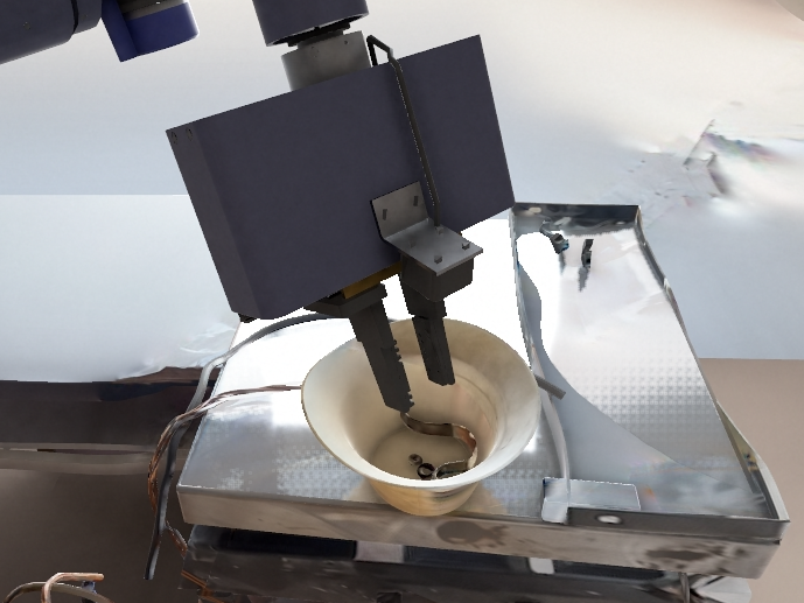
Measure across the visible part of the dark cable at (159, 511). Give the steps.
True size: about 13.0 cm
Opposite edges: (143, 578), (182, 423)
Size in the image = sqrt((182 - 143)^2 + (578 - 423)^2) = 160 px
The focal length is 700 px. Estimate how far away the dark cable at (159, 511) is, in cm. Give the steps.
Distance from the camera = focal length * true size / size in the image = 700 * 13.0 / 160 = 56.9 cm
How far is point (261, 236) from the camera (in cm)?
27.4
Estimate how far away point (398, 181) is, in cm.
30.6
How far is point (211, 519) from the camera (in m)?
0.503
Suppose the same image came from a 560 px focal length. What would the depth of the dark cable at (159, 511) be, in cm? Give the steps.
Distance from the camera = focal length * true size / size in the image = 560 * 13.0 / 160 = 45.5 cm
